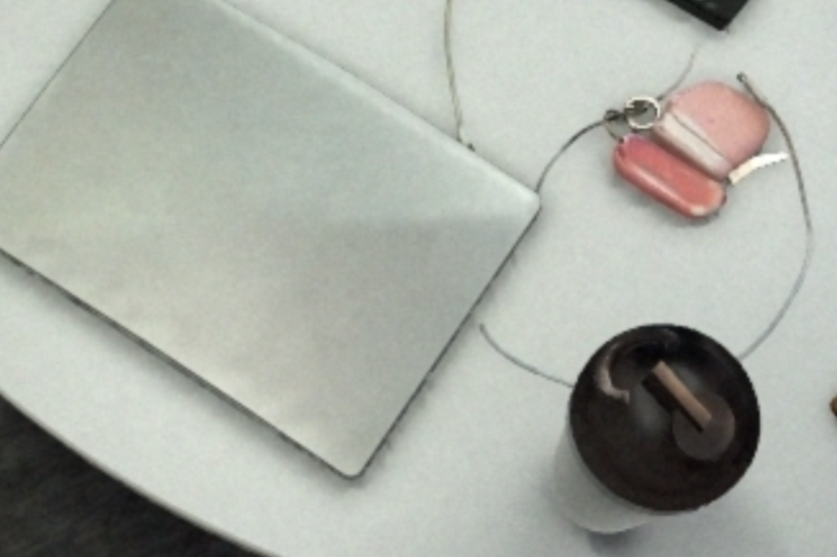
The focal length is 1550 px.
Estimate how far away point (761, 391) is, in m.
0.967
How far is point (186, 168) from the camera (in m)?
0.998
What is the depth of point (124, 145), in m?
1.003
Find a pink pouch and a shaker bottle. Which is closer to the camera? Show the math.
Pink pouch: pixel (684, 162), depth ≈ 99.7 cm
Shaker bottle: pixel (627, 465), depth ≈ 73.5 cm
Compare the depths: 73.5 < 99.7
Answer: shaker bottle
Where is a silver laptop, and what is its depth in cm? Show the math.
Position in the image: (247, 224)
Opposite edges: (48, 79), (451, 343)
Size in the image = √((451 − 48)² + (343 − 79)²) = 482 px
Physical size ≈ 31.4 cm
Distance = focal length × physical size / size in the image = 1550 × 31.4 / 482 = 101.0 cm
